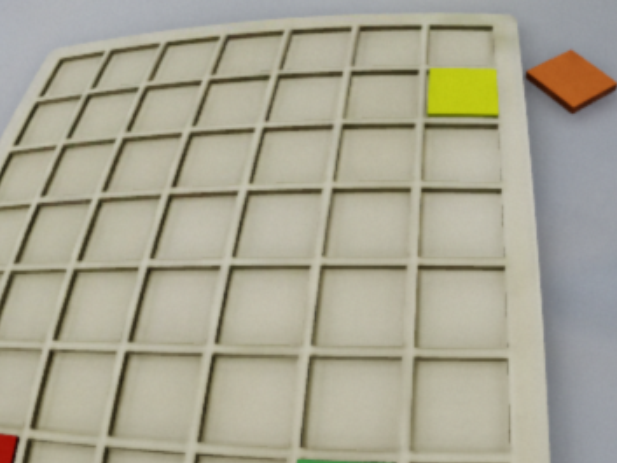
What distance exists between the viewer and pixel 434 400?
0.525 feet

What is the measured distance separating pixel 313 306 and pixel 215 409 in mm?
40

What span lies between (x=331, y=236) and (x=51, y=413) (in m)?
0.101

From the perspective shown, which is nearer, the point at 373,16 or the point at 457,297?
the point at 457,297

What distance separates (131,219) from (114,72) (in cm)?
9.0

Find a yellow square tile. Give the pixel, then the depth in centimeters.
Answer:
[453, 82], 22.5 centimeters

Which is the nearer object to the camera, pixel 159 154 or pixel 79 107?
pixel 159 154

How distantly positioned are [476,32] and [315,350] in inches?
5.90

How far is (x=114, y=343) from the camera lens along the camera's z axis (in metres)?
0.187

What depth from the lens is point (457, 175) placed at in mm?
203

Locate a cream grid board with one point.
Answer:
[156, 350]

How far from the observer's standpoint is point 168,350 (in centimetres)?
18.2

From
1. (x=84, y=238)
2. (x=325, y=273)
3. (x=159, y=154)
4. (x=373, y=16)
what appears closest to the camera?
(x=325, y=273)

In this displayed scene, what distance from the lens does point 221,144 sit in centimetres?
23.2

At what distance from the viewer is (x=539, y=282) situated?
0.172m

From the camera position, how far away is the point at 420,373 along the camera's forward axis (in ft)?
0.543

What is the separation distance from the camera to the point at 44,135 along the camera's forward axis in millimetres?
259

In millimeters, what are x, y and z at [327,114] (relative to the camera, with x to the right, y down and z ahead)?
(6, -42, 231)

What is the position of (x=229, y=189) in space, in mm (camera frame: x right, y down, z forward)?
(-26, -14, 214)

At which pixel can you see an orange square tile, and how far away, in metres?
(561, 79), 0.222 metres
